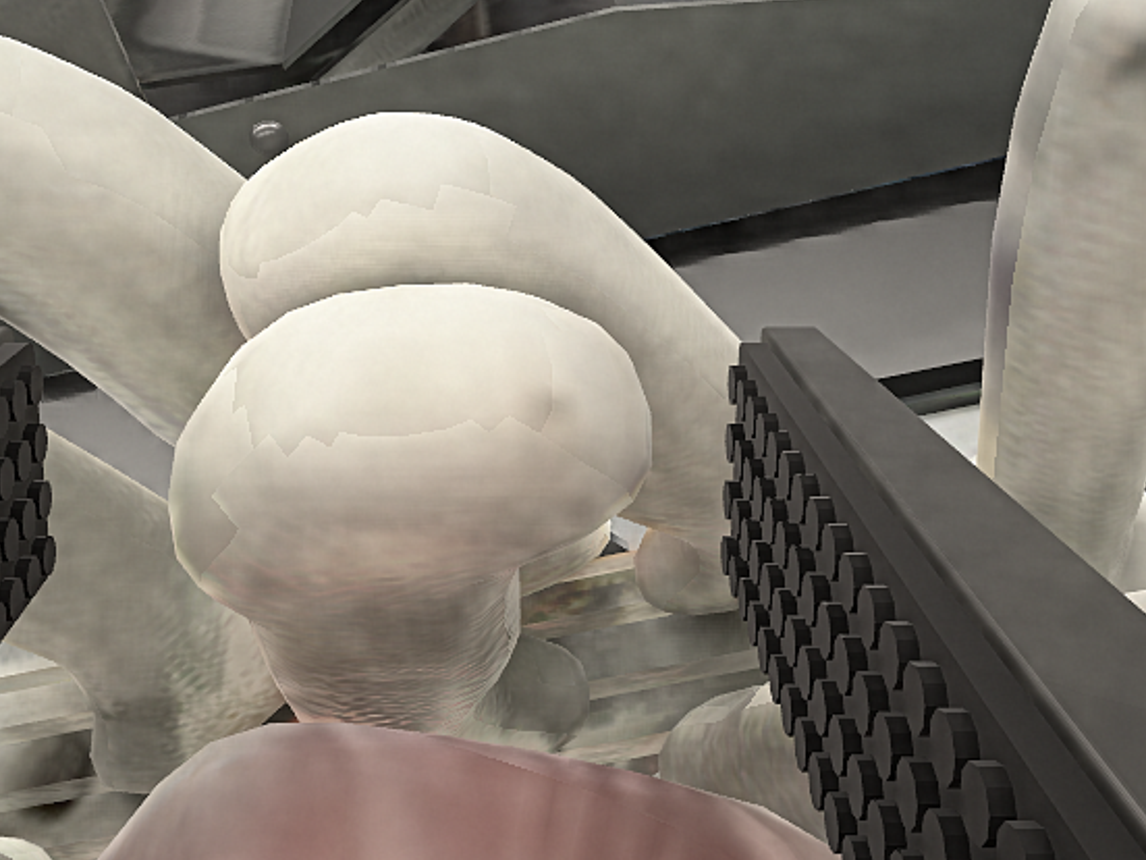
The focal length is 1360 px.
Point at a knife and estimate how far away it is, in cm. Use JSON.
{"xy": [374, 532], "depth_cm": 10.4}
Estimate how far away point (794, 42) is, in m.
0.260
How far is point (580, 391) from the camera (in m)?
0.108
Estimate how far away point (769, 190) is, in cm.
27.9
